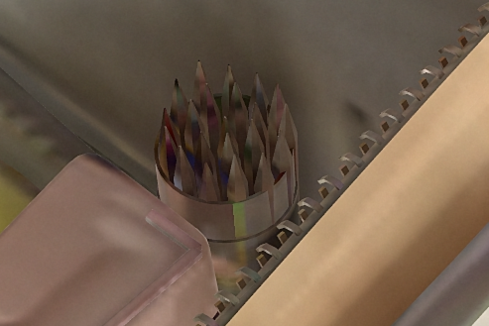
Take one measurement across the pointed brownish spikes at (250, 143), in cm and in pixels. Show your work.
Actual size ≈ 4.6 cm
Edge pixels: (162, 113), (298, 160)
Size in pixels = √((298 − 162)² + (160 − 113)²) = 144 px
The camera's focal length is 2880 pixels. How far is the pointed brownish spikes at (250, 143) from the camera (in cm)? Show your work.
Depth = focal length × actual size / size in pixels = 2880 × 4.6 / 144 = 92.0 cm
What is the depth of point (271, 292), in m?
0.71
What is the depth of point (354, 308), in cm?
72.1
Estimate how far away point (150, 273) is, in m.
0.85
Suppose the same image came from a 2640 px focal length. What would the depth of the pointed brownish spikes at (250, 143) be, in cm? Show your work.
Depth = focal length × actual size / size in pixels = 2640 × 4.6 / 144 = 84.3 cm
